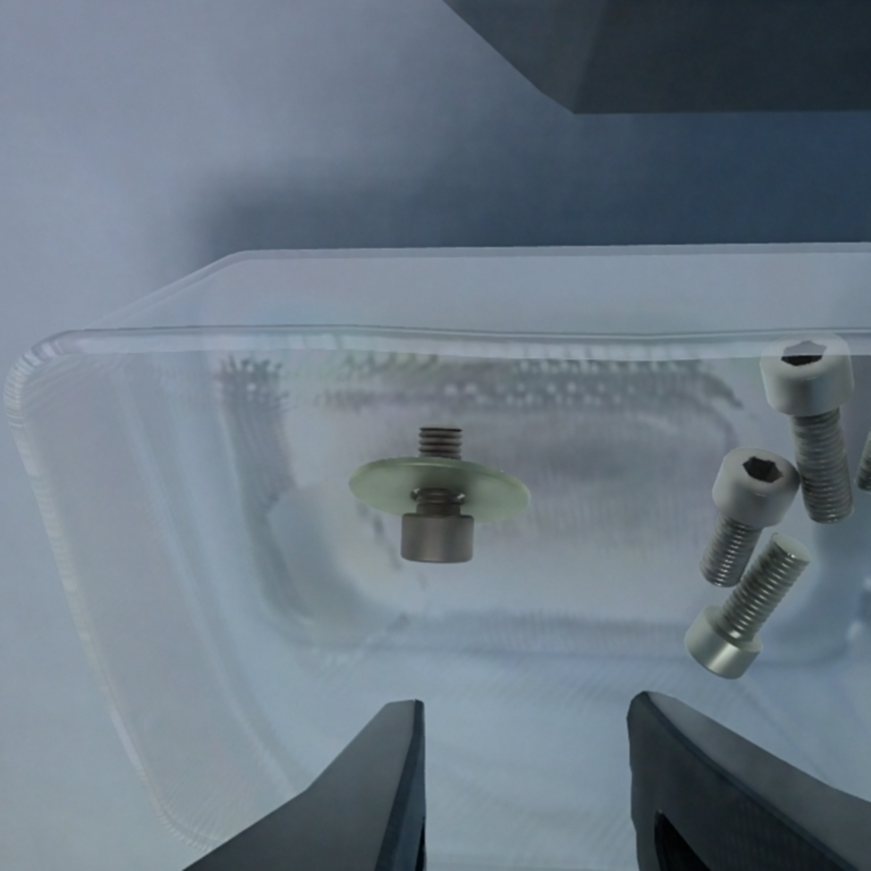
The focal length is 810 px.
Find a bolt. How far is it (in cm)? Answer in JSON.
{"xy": [440, 537], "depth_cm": 13.9}
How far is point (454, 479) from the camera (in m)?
0.135
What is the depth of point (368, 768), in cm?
7.4
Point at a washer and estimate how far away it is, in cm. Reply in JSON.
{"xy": [377, 480], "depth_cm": 13.9}
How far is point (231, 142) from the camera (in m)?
0.130
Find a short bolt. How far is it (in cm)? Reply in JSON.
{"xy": [749, 484], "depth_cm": 13.6}
